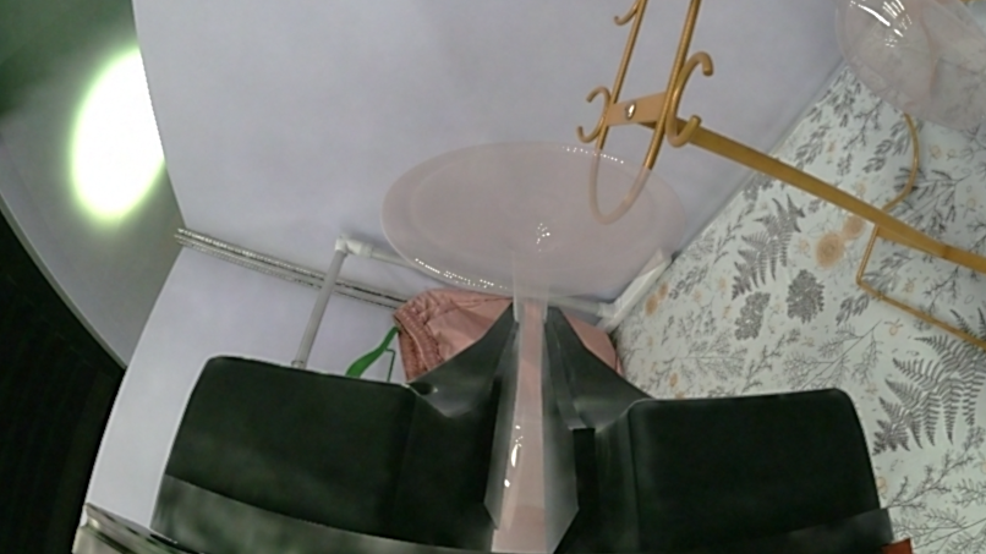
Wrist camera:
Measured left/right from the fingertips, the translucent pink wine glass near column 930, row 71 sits 16.9 cm to the right.
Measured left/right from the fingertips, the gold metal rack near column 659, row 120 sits 4.6 cm to the right.
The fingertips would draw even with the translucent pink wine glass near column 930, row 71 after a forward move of 7.1 cm.
